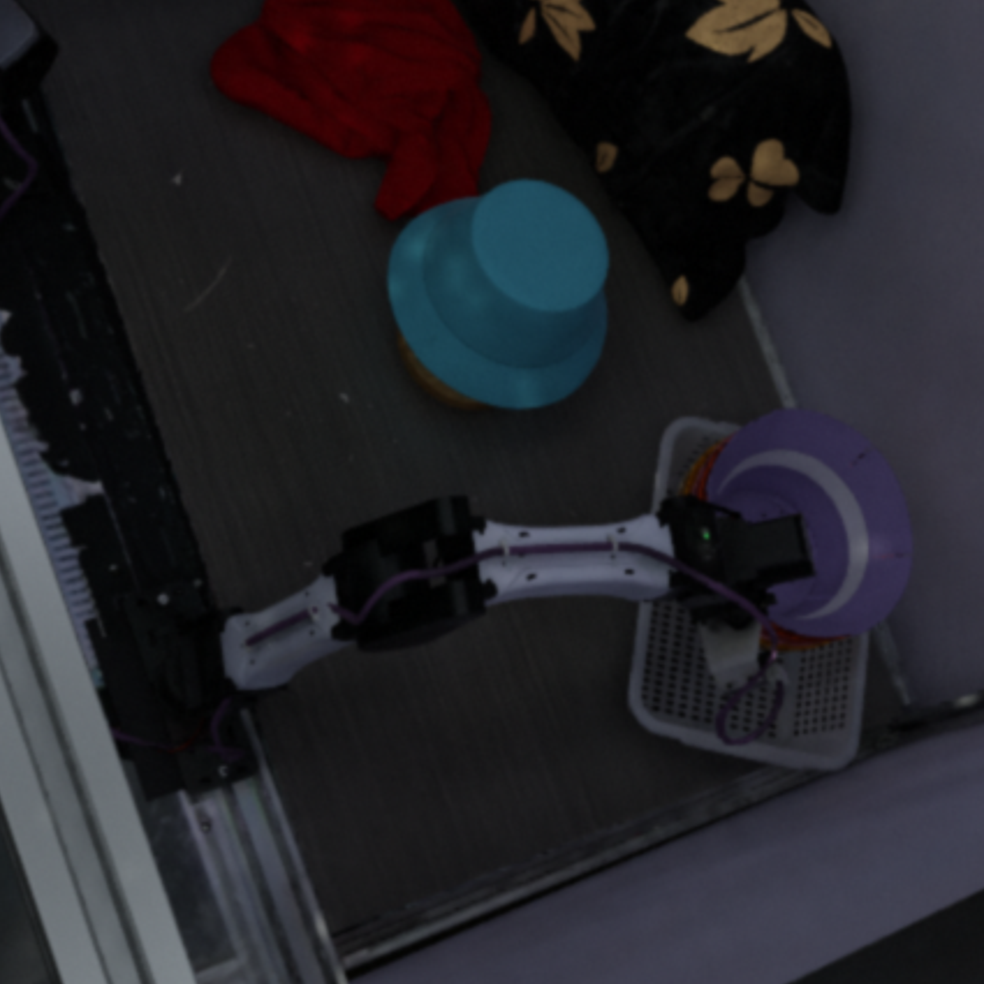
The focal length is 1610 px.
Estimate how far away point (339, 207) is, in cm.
172.2
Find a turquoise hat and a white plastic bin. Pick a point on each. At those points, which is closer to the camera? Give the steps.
Turquoise hat: at (533, 325), depth ≈ 153.1 cm
White plastic bin: at (804, 746), depth ≈ 173.7 cm
Comparison: 153.1 < 173.7
Closer: turquoise hat
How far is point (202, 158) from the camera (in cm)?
167.3
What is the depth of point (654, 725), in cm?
160.1
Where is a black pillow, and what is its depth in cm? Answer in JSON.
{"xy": [635, 38], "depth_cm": 164.6}
